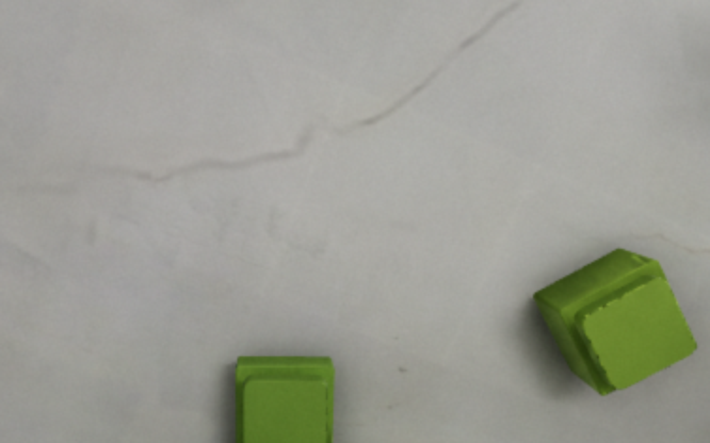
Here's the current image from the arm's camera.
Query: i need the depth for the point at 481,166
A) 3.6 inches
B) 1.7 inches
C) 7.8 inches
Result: C
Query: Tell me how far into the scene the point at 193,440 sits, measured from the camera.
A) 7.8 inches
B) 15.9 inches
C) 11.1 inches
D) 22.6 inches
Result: A
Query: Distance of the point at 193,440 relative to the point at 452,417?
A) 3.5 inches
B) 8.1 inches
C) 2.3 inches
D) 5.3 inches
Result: A
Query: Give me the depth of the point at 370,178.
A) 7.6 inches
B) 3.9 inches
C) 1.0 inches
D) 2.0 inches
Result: A
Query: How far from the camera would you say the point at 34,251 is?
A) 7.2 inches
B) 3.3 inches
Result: A
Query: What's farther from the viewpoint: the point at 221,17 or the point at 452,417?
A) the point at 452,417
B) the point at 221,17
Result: A
